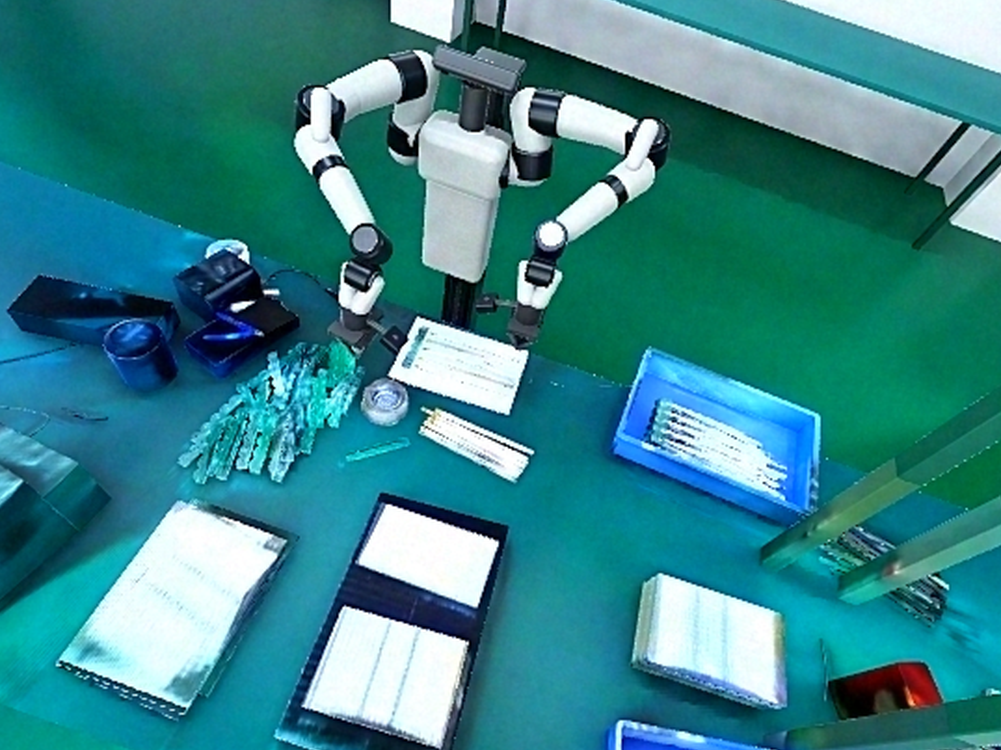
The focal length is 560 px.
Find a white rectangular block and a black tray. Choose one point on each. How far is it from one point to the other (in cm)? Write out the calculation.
White rectangular block: at (683, 611), depth ~ 100.3 cm
Black tray: at (443, 613), depth ~ 97.8 cm
Difference across the image ~ 42.3 cm
Depth difference = 100.3 - 97.8 = 2.5 cm
Total distance = sqrt(difference across the image**2 + depth difference**2) = sqrt(42.3**2 + 2.5**2) = 42.4 cm
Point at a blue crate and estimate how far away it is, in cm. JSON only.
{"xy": [717, 399], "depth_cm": 141.8}
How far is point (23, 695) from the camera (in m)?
0.846
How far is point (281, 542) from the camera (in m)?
1.006
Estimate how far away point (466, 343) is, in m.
1.384
